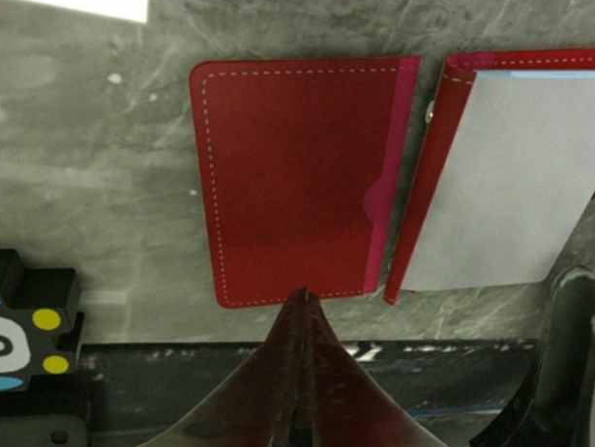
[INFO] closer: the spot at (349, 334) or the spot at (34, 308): spot at (34, 308)
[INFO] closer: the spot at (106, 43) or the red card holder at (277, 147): spot at (106, 43)
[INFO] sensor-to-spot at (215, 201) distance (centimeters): 15.4
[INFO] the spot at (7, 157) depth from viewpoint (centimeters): 13.3
